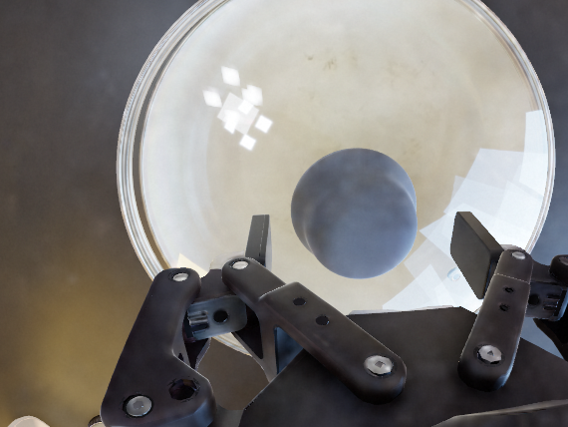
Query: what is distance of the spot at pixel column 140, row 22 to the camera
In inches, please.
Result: Roughly 9.7in from the viewpoint.
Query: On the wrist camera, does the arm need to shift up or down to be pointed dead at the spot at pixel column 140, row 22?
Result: Looks like up.
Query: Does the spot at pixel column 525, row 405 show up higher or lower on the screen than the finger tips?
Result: The spot at pixel column 525, row 405 is lower in the photo.
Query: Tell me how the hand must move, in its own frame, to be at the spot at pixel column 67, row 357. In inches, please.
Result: 11.9in to the left, 9.3in down and 5.2in forward in the gripper frame.
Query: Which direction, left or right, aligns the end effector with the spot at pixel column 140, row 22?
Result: Left, as far as I can tell.
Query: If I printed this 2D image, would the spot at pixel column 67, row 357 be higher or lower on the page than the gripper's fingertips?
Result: The spot at pixel column 67, row 357 is lower in the 2D image.
